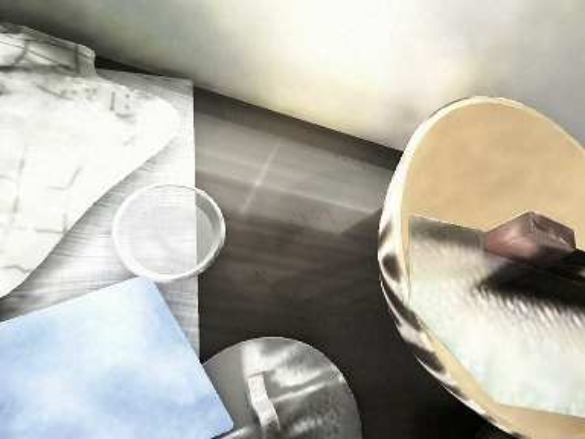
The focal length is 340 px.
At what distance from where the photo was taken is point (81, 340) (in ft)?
0.937

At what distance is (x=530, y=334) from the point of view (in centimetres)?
24.6

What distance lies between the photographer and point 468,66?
33.1 centimetres

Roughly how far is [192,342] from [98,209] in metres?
0.154

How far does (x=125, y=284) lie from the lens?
304 millimetres

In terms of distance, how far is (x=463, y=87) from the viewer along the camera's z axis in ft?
1.178

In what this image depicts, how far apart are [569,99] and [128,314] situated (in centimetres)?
49.6

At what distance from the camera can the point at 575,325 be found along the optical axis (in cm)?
26.1

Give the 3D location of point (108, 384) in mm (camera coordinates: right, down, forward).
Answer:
(-145, 131, 280)

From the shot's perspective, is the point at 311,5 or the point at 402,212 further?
the point at 402,212

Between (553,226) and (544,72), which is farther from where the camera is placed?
(544,72)

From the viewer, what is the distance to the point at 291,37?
0.332 m

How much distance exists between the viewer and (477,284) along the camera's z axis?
0.244 m

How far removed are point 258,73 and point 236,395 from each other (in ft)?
1.083

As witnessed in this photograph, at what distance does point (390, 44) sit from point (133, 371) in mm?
371

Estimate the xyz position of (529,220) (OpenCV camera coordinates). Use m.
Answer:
(0.155, 0.000, 0.209)

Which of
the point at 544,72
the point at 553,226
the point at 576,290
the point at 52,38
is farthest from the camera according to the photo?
the point at 52,38
